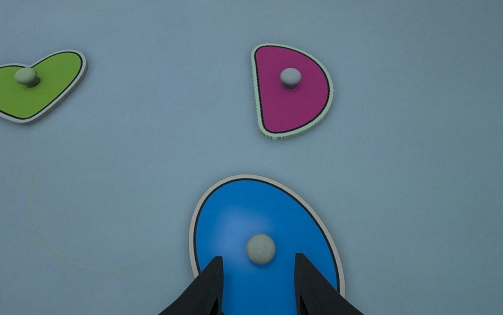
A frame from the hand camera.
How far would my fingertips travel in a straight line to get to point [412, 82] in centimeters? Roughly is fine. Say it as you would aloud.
sixteen centimetres

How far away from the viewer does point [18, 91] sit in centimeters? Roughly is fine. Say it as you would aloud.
eighteen centimetres

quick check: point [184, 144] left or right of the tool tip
left

